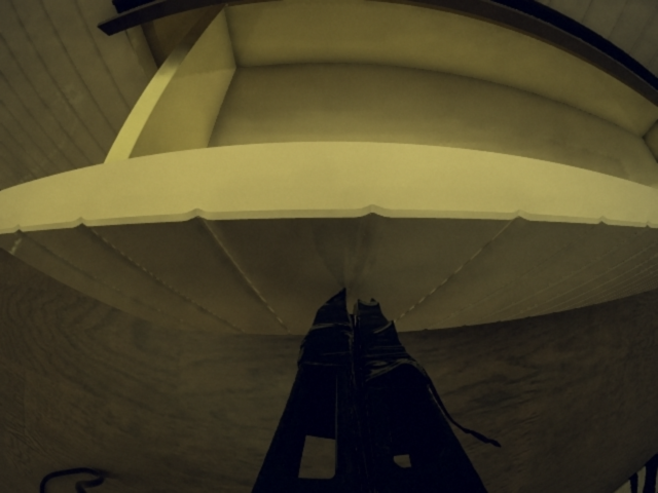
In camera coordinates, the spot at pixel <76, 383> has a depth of 9.7 inches.
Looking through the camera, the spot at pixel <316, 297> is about 3.4 inches away.
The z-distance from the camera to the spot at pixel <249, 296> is 3.4 inches.
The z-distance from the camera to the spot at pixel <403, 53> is 7.7 inches.
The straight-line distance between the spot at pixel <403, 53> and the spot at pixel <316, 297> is 8.5 inches.
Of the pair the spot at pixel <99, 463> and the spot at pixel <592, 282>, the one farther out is the spot at pixel <99, 463>.
